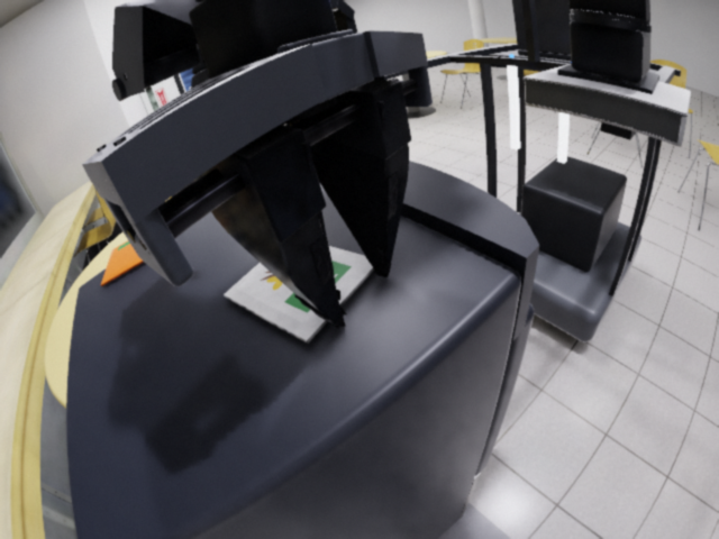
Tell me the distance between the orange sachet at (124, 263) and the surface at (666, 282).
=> 196.3 cm
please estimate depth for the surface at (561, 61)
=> 74.3 cm
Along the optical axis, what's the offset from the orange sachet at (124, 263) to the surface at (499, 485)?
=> 56.2 cm
